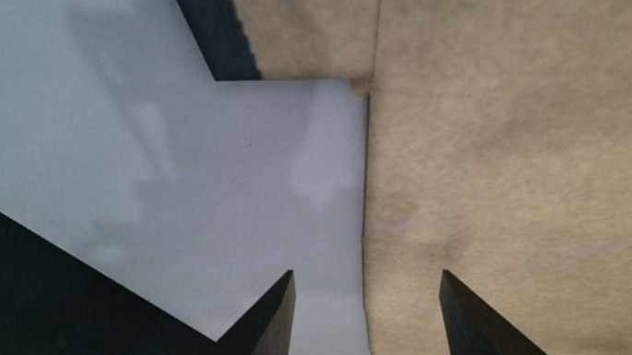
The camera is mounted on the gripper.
- Camera distance of the point at (9, 251)?
(A) 24.9cm
(B) 38.7cm
(C) 16.0cm
- A
- What's the extra depth of the point at (185, 219) beyond the point at (445, 91)?
(A) 4.1cm
(B) 8.5cm
- B
- From where the camera stands, is the point at (190, 328) or the point at (264, 26) closer?
(A) the point at (190, 328)
(B) the point at (264, 26)
- B
